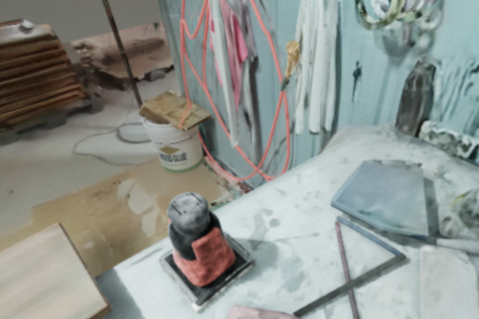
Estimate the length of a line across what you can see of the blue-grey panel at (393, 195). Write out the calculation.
Real span: about 13.0 cm
Edges: (350, 176), (426, 210)
Span in the image = sqrt((426 - 350)^2 + (210 - 176)^2) = 83 px
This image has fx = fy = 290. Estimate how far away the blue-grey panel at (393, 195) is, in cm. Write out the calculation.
Depth = focal length * real span / span in the image = 290 * 13.0 / 83 = 45.4 cm
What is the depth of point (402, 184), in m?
0.50
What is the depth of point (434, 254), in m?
0.43
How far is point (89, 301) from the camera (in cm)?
35.4
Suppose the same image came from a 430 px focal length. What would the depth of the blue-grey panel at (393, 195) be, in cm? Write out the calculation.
Depth = focal length * real span / span in the image = 430 * 13.0 / 83 = 67.3 cm
